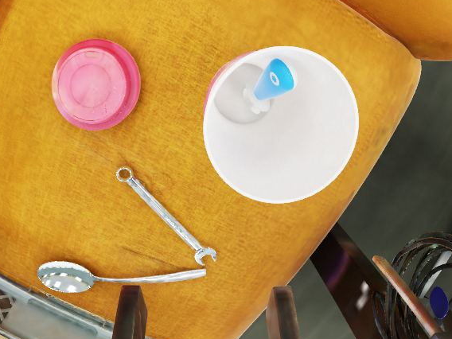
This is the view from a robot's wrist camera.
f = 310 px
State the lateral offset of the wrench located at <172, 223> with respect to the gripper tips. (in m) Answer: 0.041 m to the left
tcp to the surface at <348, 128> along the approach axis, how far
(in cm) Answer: 8.9 cm
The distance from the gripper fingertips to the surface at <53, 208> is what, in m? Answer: 0.308 m
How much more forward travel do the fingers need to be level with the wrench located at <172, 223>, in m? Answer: 0.199 m
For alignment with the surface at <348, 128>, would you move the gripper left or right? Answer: right
